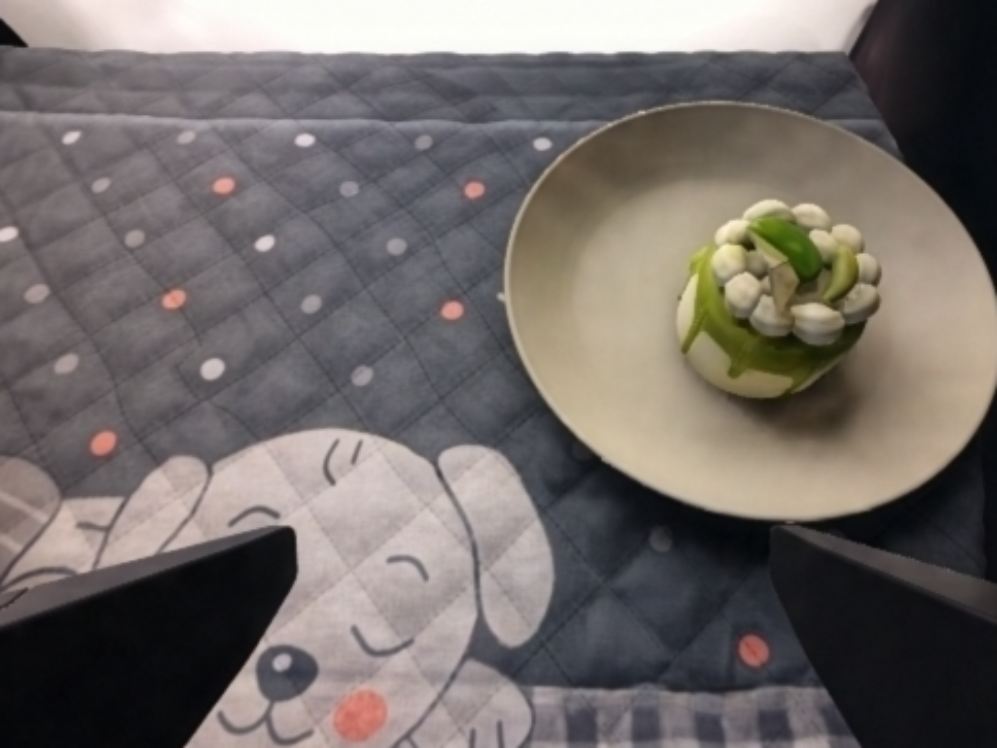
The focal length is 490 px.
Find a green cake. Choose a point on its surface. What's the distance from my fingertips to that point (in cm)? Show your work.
Where the fingertips would meet: at (533, 557), depth ~ 9.1 cm
Green cake: at (773, 262), depth ~ 15.9 cm
Ahead = object depth - fingertip depth = 15.9 - 9.1 = 6.8 cm
Right of the fingertips ~ 7.3 cm
Down from the fingertips ~ -6.9 cm
Total distance = sqrt(ahead**2 + right**2 + down**2) = sqrt(6.8**2 + 7.3**2 + (-6.9)**2) = 12.1 cm
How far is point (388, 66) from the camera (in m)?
0.294
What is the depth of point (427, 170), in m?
0.260
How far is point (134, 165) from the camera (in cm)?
26.2
